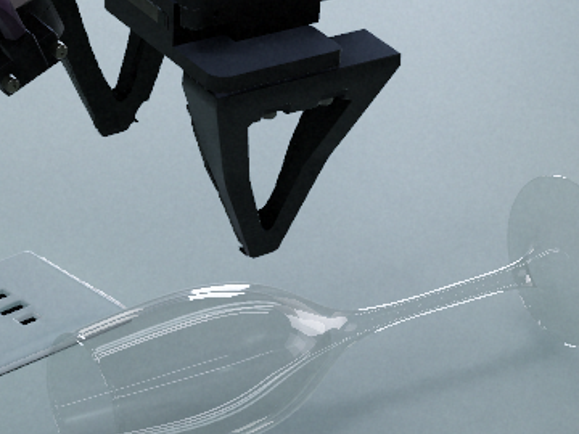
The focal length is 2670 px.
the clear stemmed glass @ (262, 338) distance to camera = 921 millimetres
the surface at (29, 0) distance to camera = 808 millimetres
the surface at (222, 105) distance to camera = 803 millimetres
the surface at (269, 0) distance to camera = 821 millimetres
